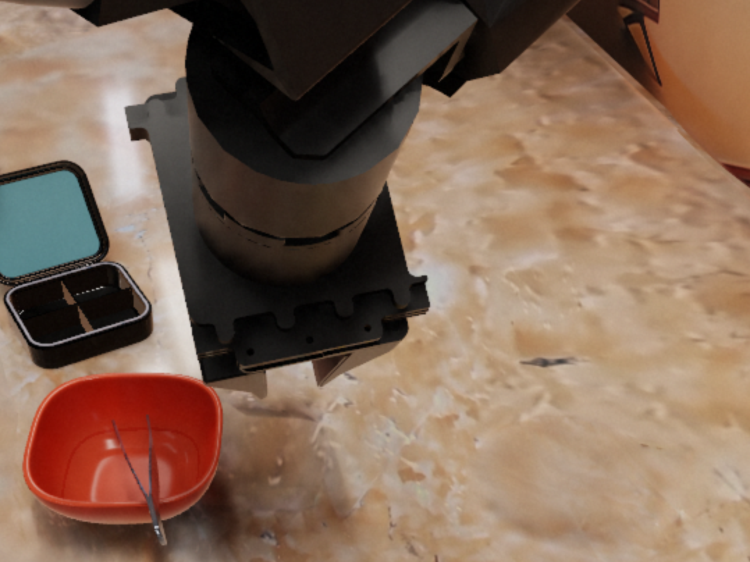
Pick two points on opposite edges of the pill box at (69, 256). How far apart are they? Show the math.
True size ≈ 7.0 cm
Opposite edges: (1, 284), (109, 240)
Apparent size = sqrt((109 - 1)^2 + (284 - 240)^2) = 117 px
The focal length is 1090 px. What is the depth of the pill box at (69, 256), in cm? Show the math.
Depth = focal length * true size / apparent size = 1090 * 7.0 / 117 = 65.2 cm
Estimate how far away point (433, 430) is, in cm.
59.6
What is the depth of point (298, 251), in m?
0.315
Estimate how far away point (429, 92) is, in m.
0.890
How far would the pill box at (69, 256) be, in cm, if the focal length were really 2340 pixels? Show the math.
Depth = focal length * true size / apparent size = 2340 * 7.0 / 117 = 140.0 cm
